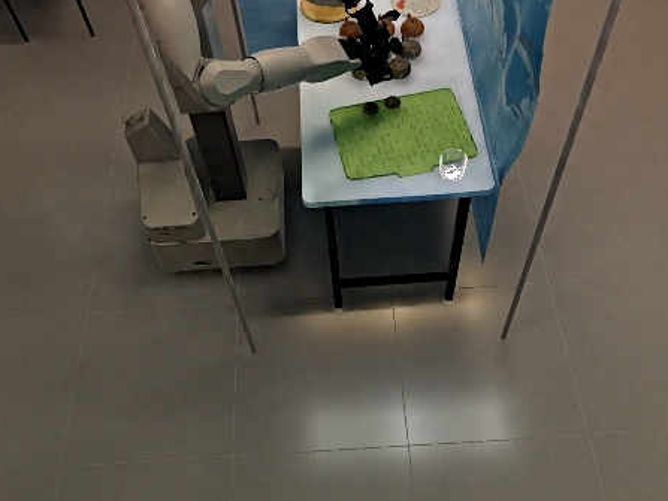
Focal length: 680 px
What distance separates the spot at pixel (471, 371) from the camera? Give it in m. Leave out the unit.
2.43

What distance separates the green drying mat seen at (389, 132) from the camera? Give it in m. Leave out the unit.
2.10

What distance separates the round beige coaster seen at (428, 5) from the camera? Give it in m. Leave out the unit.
2.43

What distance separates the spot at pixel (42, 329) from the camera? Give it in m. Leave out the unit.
2.63

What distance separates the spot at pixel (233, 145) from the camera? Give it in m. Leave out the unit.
2.40

